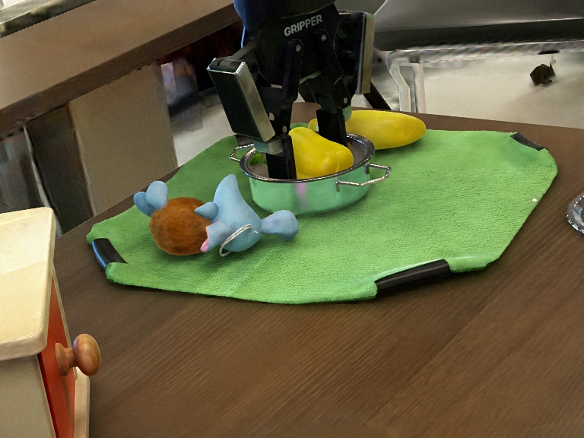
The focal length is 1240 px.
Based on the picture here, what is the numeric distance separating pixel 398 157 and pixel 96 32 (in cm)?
25.1

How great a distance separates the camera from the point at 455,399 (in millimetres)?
651

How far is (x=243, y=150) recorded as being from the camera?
3.358 ft

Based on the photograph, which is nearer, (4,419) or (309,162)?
(4,419)

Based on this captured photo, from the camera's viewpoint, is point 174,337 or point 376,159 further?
point 376,159

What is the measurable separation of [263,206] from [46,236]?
0.280 m

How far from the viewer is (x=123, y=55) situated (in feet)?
2.876

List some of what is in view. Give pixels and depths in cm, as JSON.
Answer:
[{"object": "plush toy", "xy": [236, 219], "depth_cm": 82.0}, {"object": "pot", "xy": [354, 182], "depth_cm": 88.4}]

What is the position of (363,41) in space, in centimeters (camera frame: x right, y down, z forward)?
(5.2, -12.9, 90.2)

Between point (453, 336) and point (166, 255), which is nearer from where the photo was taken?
point (453, 336)

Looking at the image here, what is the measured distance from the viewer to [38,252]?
62.1 cm

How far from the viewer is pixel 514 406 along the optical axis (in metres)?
0.638

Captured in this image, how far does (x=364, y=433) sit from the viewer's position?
0.634 m

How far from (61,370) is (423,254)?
0.902ft

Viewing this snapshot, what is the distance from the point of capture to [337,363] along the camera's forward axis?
70.1 centimetres

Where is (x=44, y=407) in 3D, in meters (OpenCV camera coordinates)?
(-0.112, 0.085, 0.563)

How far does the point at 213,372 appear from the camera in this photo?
2.327 feet

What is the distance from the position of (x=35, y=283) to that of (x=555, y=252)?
354 millimetres
